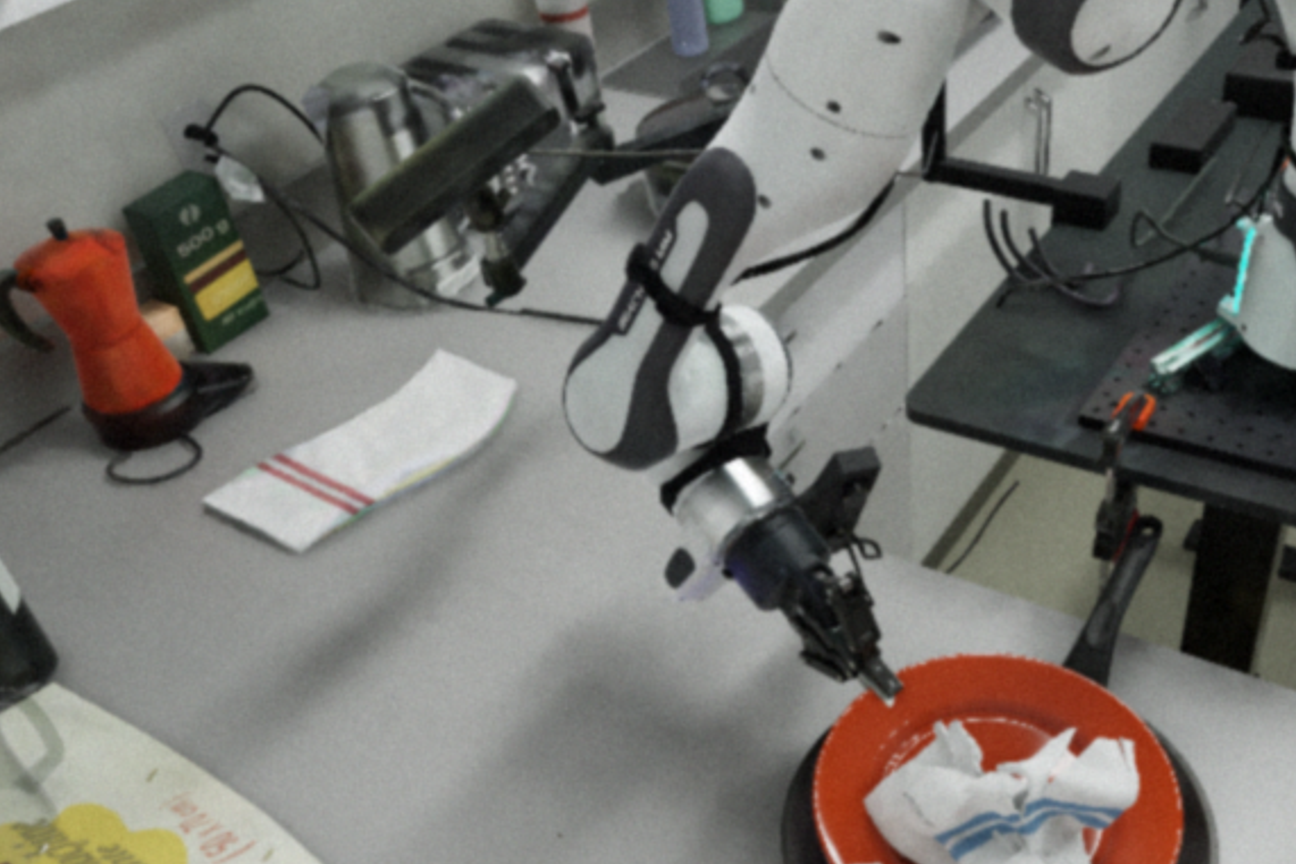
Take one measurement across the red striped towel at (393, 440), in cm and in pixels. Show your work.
Physical size ≈ 32.9 cm
Edges: (252, 530), (498, 375)
Size in pixels = √((498 − 252)² + (530 − 375)²) = 291 px
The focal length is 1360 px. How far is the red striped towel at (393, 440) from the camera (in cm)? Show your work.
Distance from the camera = focal length × physical size / size in pixels = 1360 × 32.9 / 291 = 153.8 cm
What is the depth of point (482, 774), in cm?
113.3
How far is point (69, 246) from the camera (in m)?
1.397
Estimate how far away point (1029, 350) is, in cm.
129.1
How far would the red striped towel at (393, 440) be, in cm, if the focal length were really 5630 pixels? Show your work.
Distance from the camera = focal length × physical size / size in pixels = 5630 × 32.9 / 291 = 636.5 cm
